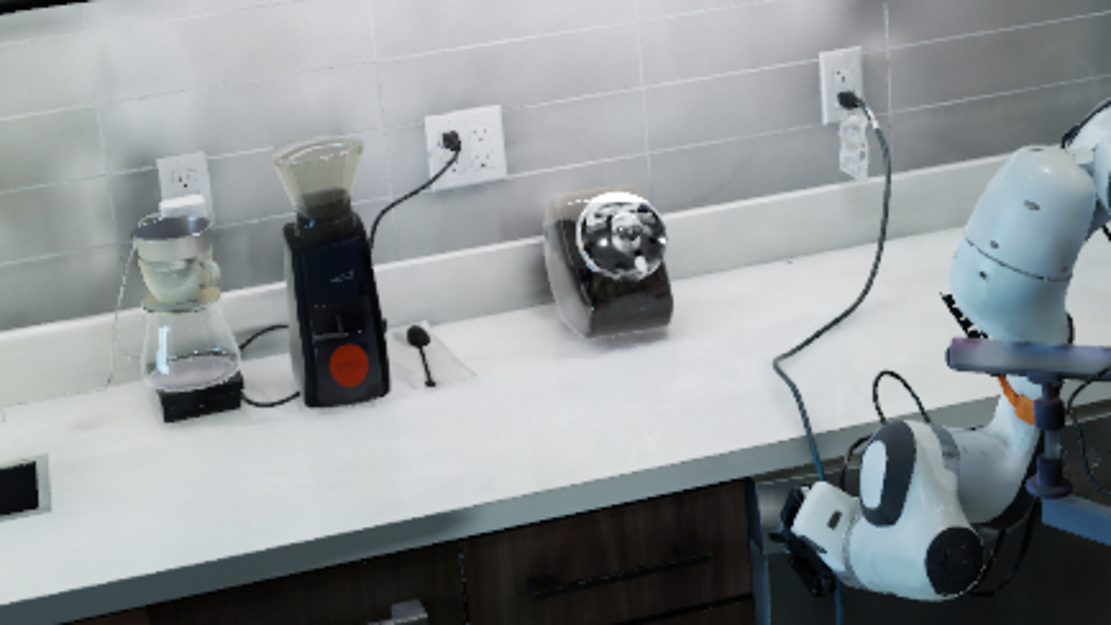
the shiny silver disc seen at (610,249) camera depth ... 2.5m
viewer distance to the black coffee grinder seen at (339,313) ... 2.4m
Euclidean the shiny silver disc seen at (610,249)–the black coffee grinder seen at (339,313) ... 0.4m
